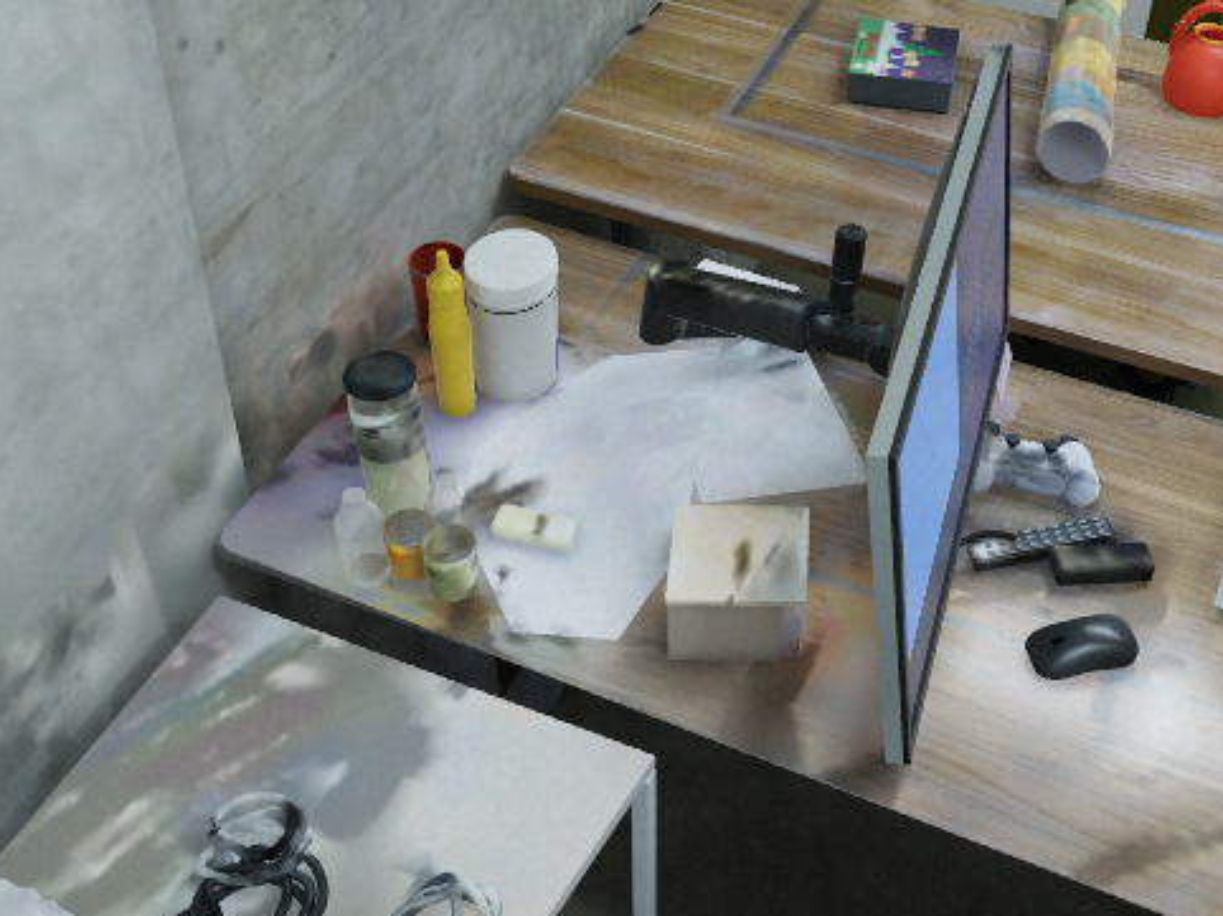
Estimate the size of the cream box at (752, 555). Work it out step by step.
True size ≈ 14.0 cm
Endpoints: (670, 555), (806, 555)
Size in pixels = 806 − 670 = 136 px
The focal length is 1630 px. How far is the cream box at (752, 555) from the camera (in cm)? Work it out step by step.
Depth = focal length × true size / size in pixels = 1630 × 14.0 / 136 = 167.8 cm
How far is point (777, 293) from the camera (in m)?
1.75
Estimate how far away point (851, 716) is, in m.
1.65
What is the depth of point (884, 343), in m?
1.67
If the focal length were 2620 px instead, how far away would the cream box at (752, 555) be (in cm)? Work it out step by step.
Depth = focal length × true size / size in pixels = 2620 × 14.0 / 136 = 269.7 cm
